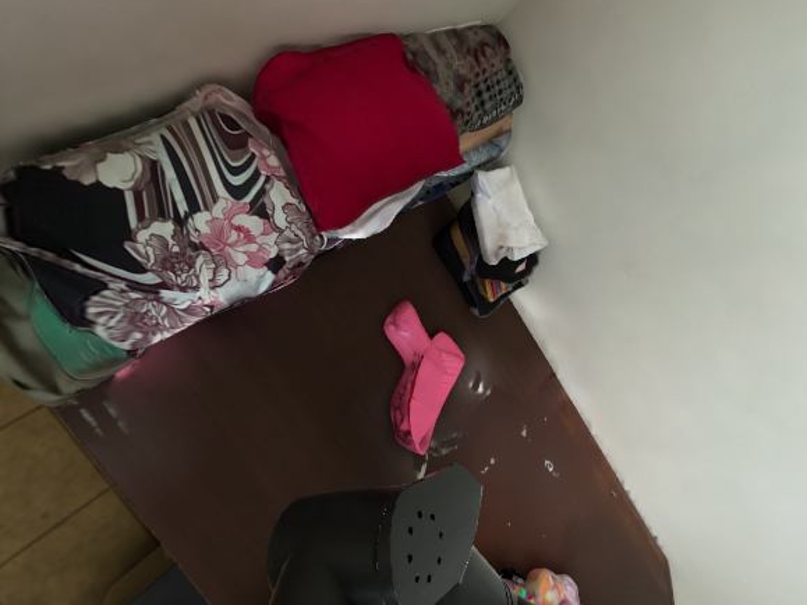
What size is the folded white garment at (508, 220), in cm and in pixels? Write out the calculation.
Actual size ~ 18.9 cm
Edges: (497, 168), (517, 259)
Apparent size = sqrt((517 - 497)**2 + (259 - 168)**2) = 93 px
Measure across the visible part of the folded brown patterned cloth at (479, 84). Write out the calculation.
Actual size ~ 18.2 cm
Edges: (443, 28), (502, 118)
Apparent size = sqrt((502 - 443)**2 + (118 - 28)**2) = 108 px
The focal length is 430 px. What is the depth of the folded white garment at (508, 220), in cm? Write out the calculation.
Distance from the camera = focal length * actual size / apparent size = 430 * 18.9 / 93 = 87.4 cm
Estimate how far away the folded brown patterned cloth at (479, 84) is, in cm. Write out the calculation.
Distance from the camera = focal length * actual size / apparent size = 430 * 18.2 / 108 = 72.5 cm
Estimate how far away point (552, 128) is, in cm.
82.4
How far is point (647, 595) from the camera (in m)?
1.111
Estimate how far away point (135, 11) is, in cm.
35.2
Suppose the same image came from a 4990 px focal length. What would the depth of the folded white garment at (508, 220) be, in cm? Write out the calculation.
Distance from the camera = focal length * actual size / apparent size = 4990 * 18.9 / 93 = 1014.1 cm
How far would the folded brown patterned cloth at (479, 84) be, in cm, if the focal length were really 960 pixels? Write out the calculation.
Distance from the camera = focal length * actual size / apparent size = 960 * 18.2 / 108 = 161.8 cm
